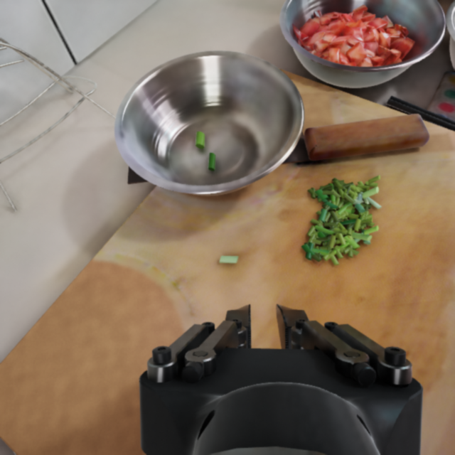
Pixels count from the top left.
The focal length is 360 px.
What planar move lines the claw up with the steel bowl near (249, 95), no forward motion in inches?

0.4 inches left; 7.0 inches up.

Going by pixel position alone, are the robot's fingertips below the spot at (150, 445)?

No.

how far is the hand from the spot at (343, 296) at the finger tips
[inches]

~3.4 inches.

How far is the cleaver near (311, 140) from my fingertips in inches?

~7.0 inches.

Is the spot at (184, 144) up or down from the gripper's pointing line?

Up.

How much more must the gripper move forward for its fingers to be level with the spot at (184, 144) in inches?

~5.4 inches.

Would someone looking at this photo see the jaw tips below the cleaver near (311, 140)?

Yes.

